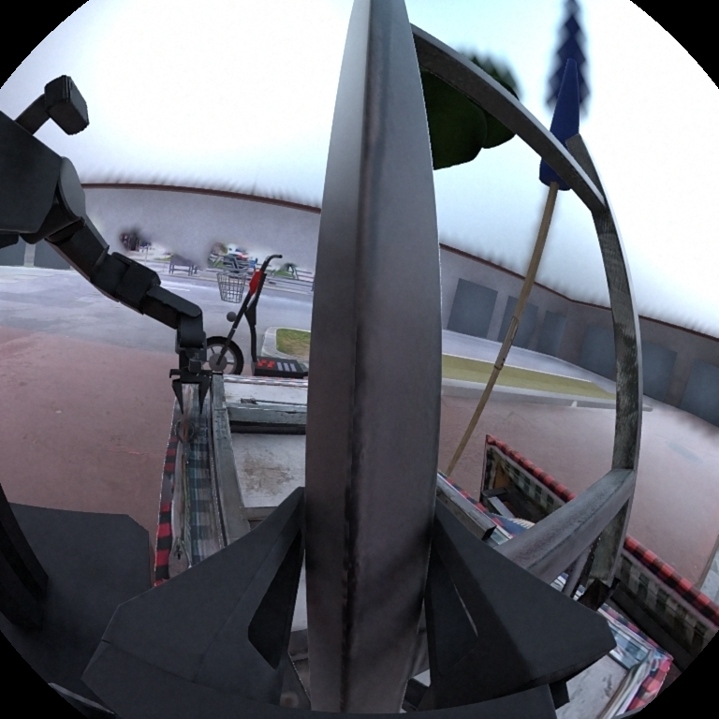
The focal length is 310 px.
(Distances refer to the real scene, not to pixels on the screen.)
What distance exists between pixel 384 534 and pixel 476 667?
0.137 feet

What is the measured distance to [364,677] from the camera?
2.48 inches

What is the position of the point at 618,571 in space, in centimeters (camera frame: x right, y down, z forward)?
(49.4, 40.5, 34.2)

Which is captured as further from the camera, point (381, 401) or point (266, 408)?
point (266, 408)

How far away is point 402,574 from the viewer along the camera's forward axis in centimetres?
7.3

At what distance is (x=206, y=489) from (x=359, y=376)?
1.576 ft

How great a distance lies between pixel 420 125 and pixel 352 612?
16.2cm

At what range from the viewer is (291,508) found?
0.265 feet

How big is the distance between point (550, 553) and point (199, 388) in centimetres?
72.8

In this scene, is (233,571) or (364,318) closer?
(233,571)

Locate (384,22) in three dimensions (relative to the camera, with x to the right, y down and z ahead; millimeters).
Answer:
(13, -179, 94)

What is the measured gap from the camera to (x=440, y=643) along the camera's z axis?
6.1 cm

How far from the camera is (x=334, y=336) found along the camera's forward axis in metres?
0.080

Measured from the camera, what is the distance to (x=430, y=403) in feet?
0.268

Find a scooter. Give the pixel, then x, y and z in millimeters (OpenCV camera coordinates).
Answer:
(275, 256), at (-513, -633, 1779)

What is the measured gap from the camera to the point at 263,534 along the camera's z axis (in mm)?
65

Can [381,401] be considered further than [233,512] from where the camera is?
No

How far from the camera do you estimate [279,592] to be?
7.4 cm
